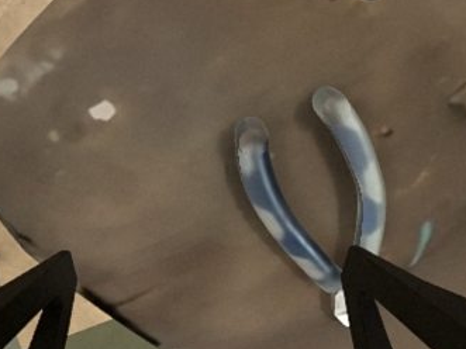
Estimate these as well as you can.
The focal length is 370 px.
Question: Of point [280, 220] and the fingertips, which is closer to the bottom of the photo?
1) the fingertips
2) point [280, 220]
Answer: 1) the fingertips

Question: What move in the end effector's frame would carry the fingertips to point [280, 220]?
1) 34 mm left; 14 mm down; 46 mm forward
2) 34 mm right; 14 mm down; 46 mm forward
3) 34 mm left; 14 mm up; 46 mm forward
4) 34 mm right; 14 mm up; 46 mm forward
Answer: 2) 34 mm right; 14 mm down; 46 mm forward

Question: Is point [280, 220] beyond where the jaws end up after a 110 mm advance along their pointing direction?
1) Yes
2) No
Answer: 2) No

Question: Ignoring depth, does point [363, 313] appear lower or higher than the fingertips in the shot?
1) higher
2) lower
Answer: 2) lower

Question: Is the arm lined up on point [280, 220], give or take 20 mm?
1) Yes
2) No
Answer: 2) No

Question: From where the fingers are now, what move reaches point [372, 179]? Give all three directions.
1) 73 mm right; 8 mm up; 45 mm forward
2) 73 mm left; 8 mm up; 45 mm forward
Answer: 1) 73 mm right; 8 mm up; 45 mm forward

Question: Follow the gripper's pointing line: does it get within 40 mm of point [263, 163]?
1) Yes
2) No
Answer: 1) Yes

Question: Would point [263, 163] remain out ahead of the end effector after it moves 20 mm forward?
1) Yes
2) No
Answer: 1) Yes

